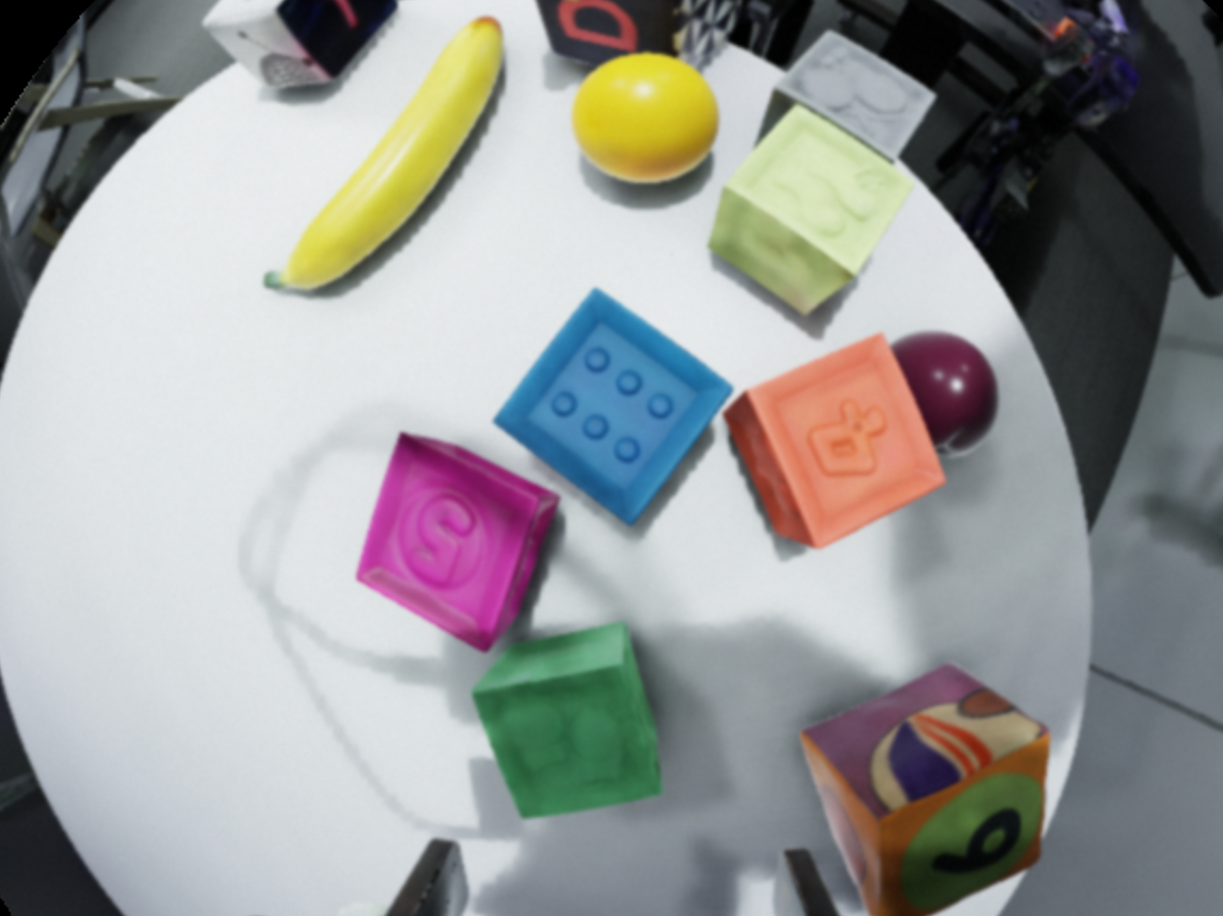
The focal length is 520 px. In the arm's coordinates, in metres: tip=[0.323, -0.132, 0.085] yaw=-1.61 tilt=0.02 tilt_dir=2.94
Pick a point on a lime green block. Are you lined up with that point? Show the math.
Lime green block: at (792, 226)
Where the gripper would land: (629, 763)
Gap right in the picture ≈ 0.054 m
Gap up in the picture ≈ 0.182 m
Picture right, in the arm's axes = (cos(yaw), sin(yaw)) = (cos(-1.61), sin(-1.61)) = (-0.039, -0.999)
Picture up, in the arm's axes = (-sin(yaw), cos(yaw)) = (0.999, -0.039)
Move = gap right × picture right + gap up × picture up = 0.054 × (-0.039, -0.999) + 0.182 × (0.999, -0.039) = (0.180, -0.061) m
New position = tip + move = (0.323, -0.132) + (0.180, -0.061) = (0.503, -0.193) m
Length of the move = √(0.180² + (-0.061)²) = 0.190 m
Lined up (within 0.02 m)? 0.190 ≥ 0.02, so no
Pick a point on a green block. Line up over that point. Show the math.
Green block: at (542, 714)
Where the gripper would land: (629, 763)
Gap right in the picture ≈ -0.029 m
Gap up in the picture ≈ 0.020 m
Picture right, in the arm's axes = (cos(yaw), sin(yaw)) = (cos(-1.61), sin(-1.61)) = (-0.039, -0.999)
Picture up, in the arm's axes = (-sin(yaw), cos(yaw)) = (0.999, -0.039)
Move = gap right × picture right + gap up × picture up = -0.029 × (-0.039, -0.999) + 0.020 × (0.999, -0.039) = (0.021, 0.028) m
New position = tip + move = (0.323, -0.132) + (0.021, 0.028) = (0.344, -0.104) m
Length of the move = √(0.021² + 0.028²) = 0.035 m
Lined up to begin with (within 0.02 m)? 0.035 ≥ 0.02, so no
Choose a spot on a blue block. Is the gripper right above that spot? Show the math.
Blue block: at (617, 437)
Where the gripper would land: (629, 763)
Gap right in the picture ≈ -0.003 m
Gap up in the picture ≈ 0.110 m
Picture right, in the arm's axes = (cos(yaw), sin(yaw)) = (cos(-1.61), sin(-1.61)) = (-0.039, -0.999)
Picture up, in the arm's axes = (-sin(yaw), cos(yaw)) = (0.999, -0.039)
Move = gap right × picture right + gap up × picture up = -0.003 × (-0.039, -0.999) + 0.110 × (0.999, -0.039) = (0.110, -0.001) m
New position = tip + move = (0.323, -0.132) + (0.110, -0.001) = (0.433, -0.133) m
Length of the move = √(0.110² + (-0.001)²) = 0.110 m
Lined up (within 0.02 m)? 0.110 ≥ 0.02, so no
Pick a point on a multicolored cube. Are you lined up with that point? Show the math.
Multicolored cube: at (929, 796)
Where the gripper would land: (629, 763)
Gap right in the picture ≈ 0.100 m
Gap up in the picture ≈ -0.006 m
Picture right, in the arm's axes = (cos(yaw), sin(yaw)) = (cos(-1.61), sin(-1.61)) = (-0.039, -0.999)
Picture up, in the arm's axes = (-sin(yaw), cos(yaw)) = (0.999, -0.039)
Move = gap right × picture right + gap up × picture up = 0.100 × (-0.039, -0.999) + (-0.006) × (0.999, -0.039) = (-0.010, -0.100) m
New position = tip + move = (0.323, -0.132) + (-0.010, -0.100) = (0.313, -0.232) m
Length of the move = √((-0.010)² + (-0.100)²) = 0.100 m
Lined up (within 0.02 m)? 0.100 ≥ 0.02, so no
